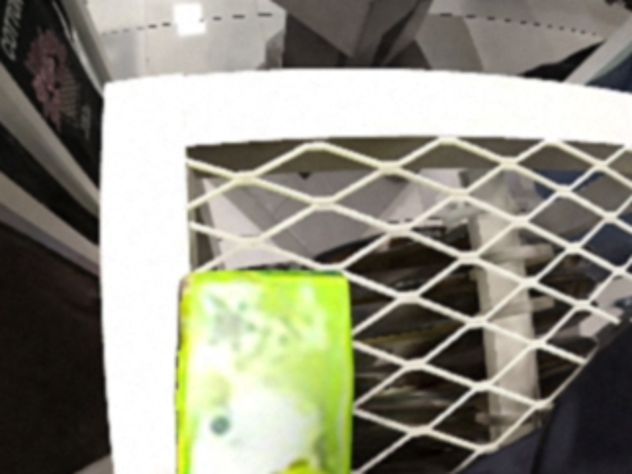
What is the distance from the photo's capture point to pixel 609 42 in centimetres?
61.7

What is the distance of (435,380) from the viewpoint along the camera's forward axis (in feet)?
1.129

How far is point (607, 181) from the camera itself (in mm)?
345

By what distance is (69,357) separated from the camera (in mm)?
636

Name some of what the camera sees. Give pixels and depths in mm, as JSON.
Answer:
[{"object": "green rectangular block", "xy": [261, 324], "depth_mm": 121}, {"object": "white rack", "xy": [149, 136], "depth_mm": 168}]

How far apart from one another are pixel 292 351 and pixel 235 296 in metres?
0.021

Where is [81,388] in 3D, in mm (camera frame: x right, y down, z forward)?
(-377, 247, 652)

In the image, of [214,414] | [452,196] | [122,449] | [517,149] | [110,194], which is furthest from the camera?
[517,149]

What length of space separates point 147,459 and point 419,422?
0.258 meters

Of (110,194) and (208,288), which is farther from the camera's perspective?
(110,194)

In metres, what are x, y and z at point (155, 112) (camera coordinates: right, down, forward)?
(-0.063, -0.050, 0.171)

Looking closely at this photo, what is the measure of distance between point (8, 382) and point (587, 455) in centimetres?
53.6

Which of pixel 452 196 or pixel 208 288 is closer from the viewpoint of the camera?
pixel 208 288

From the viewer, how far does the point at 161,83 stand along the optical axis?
0.175 meters

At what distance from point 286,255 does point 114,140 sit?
0.081m

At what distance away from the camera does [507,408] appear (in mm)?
224

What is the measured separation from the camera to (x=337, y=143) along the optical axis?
184mm

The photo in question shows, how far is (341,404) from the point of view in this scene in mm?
118
